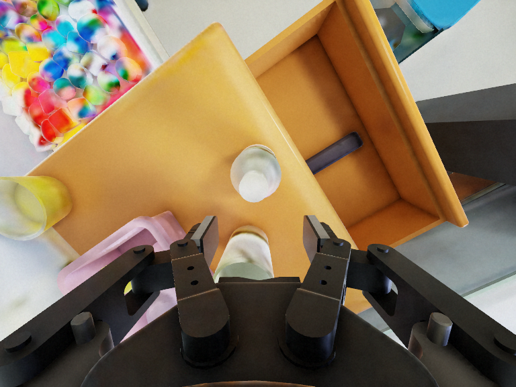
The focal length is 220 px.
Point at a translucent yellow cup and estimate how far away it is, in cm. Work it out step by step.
Location: (22, 194)
Endpoints: (36, 176), (36, 237)
Span in the image = 237 - 176 = 61 px
Actual span ~ 8.8 cm
Distance = focal length * actual span / span in the image = 220 * 8.8 / 61 = 31.7 cm
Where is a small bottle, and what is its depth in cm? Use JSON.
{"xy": [259, 170], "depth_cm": 21.0}
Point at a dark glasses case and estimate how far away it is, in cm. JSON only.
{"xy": [347, 144], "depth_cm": 48.8}
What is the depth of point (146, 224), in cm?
27.4
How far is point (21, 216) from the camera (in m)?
0.344
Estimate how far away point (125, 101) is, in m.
0.317
